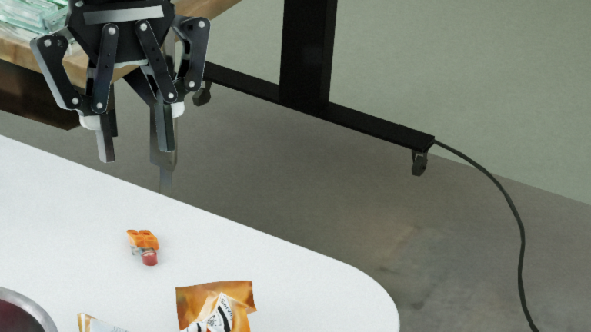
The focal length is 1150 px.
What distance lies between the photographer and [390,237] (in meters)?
2.29

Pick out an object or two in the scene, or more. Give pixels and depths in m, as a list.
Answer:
- small orange toy (142, 241): 0.916 m

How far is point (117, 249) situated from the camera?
923 mm

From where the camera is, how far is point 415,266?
2210 mm

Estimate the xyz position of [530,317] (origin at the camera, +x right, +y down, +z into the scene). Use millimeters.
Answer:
(418, 270, 2048)

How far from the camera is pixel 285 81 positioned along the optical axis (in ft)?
8.27

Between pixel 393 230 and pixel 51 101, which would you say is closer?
pixel 51 101

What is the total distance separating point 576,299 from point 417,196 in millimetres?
424

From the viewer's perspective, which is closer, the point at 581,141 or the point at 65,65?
the point at 65,65

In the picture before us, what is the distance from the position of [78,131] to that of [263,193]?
0.46m

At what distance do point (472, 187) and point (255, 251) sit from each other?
1592 mm

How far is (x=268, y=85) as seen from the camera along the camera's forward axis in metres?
2.62

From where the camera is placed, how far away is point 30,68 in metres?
1.33

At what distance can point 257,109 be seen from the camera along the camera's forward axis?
2701mm

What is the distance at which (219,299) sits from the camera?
79.3 cm

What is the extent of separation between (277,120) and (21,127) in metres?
0.58

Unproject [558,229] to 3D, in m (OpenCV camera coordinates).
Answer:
(0.538, 0.130, 2.358)

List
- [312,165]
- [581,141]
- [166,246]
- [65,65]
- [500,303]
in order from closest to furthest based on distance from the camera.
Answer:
1. [166,246]
2. [65,65]
3. [500,303]
4. [312,165]
5. [581,141]
